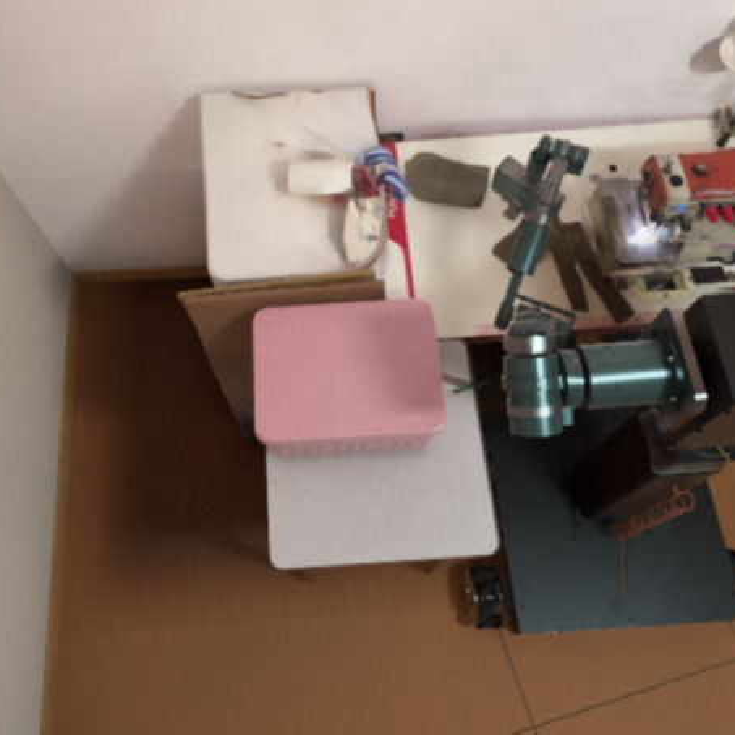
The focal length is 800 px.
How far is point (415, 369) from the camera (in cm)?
152.3
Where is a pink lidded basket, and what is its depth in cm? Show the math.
Location: (329, 363)
Endpoints: (254, 377), (440, 366)
Size in the image = √((440 − 254)² + (377 − 366)²) = 186 px
Physical size ≈ 35.5 cm
Distance from the camera = focal length × physical size ÷ size in the image = 800 × 35.5 ÷ 186 = 152.7 cm
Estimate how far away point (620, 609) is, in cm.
196.5
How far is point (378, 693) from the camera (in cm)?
215.0
